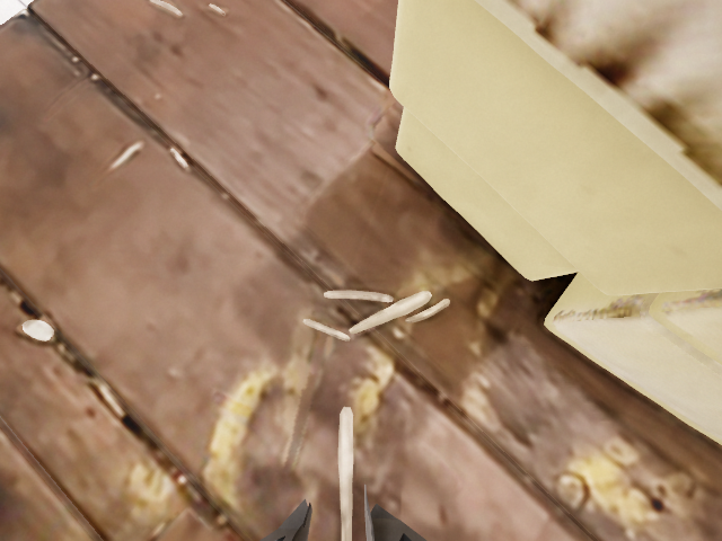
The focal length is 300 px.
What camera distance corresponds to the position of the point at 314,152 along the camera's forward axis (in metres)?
0.145

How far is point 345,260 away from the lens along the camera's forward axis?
13.7 centimetres

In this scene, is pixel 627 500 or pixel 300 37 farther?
pixel 300 37

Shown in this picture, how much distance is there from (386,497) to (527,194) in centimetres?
12.4

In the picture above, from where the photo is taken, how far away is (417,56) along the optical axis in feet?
0.242

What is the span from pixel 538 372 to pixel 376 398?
70 millimetres

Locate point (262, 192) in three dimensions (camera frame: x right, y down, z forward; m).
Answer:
(-0.046, -0.037, 0.142)

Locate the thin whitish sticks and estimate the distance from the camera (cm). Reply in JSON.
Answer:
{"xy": [346, 494], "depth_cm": 12.1}

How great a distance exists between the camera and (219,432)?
0.416 feet

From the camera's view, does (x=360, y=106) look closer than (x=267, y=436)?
No

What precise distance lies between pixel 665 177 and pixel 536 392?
10.6 cm

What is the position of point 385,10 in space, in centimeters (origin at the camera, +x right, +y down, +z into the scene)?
(1.3, -13.4, 15.7)

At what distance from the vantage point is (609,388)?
5.07 inches

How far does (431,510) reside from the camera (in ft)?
0.401

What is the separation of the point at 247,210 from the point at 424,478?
0.454 feet

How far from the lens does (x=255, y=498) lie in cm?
12.3

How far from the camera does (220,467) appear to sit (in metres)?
0.125

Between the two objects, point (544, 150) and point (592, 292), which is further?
point (592, 292)
